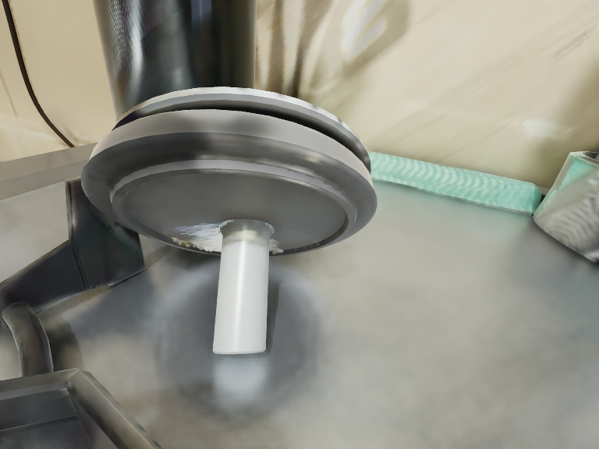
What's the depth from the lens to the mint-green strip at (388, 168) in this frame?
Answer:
26.6 centimeters
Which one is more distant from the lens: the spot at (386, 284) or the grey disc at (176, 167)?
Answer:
the spot at (386, 284)
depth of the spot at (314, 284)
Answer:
12.5 centimeters
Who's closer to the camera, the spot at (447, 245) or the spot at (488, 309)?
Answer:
the spot at (488, 309)
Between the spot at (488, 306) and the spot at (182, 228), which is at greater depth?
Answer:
the spot at (488, 306)
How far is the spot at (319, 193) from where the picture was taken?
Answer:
7.4 centimeters
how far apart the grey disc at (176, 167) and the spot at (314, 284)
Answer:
8.6 centimeters
